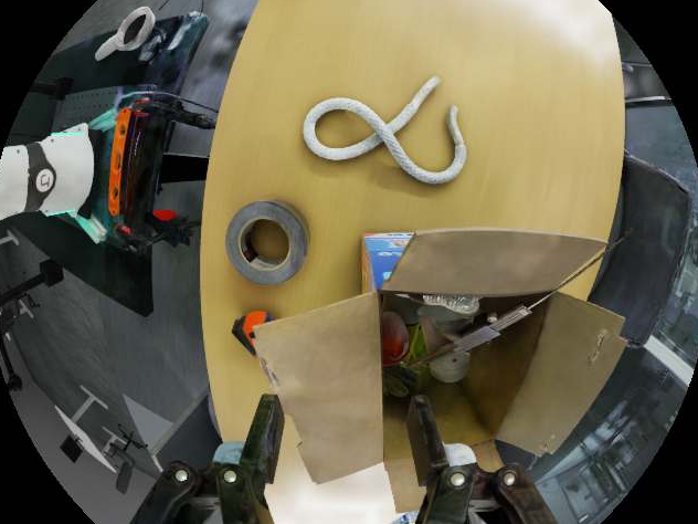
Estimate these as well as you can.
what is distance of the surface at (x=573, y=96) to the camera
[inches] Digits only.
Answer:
11.7
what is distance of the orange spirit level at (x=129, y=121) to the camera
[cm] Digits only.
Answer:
25.4
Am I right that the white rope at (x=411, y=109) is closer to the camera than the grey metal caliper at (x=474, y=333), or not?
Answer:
No.
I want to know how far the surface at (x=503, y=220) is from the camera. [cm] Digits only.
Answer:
38.4
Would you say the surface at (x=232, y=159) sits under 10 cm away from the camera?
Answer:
No.
